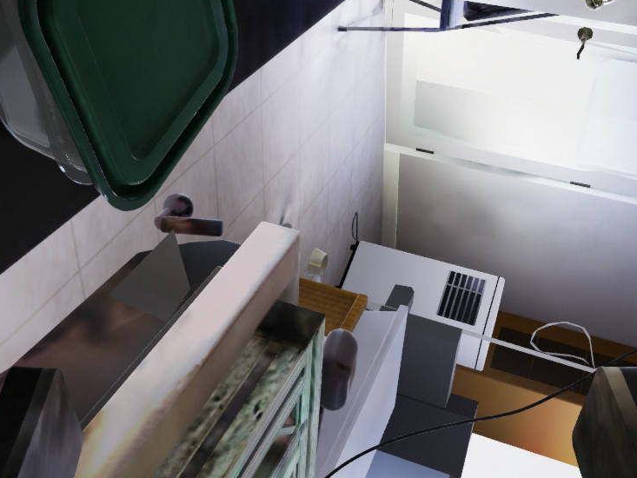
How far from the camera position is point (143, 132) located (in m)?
0.219

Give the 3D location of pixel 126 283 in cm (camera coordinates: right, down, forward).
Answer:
(-13.8, 3.2, 53.1)

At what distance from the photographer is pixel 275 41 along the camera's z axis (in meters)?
0.396

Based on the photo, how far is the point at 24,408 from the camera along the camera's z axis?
0.351 feet

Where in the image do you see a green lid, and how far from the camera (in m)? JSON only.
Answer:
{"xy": [97, 12], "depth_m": 0.186}

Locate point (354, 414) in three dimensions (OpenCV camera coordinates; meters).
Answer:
(0.100, 0.483, 2.048)

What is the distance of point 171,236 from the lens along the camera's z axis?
1.908 feet

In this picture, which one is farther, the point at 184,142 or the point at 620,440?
the point at 184,142

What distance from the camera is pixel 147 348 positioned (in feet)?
1.544

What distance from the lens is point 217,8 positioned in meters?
0.240

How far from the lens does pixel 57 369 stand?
114 millimetres

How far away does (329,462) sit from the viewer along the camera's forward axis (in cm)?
191.5

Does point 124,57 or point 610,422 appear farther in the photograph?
point 124,57

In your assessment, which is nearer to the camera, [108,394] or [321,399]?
[108,394]

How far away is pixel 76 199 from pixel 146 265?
0.290m

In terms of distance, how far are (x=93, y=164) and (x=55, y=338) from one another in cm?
31.5

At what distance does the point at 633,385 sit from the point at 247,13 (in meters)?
0.289

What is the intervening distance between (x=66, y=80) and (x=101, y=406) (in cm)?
28.9
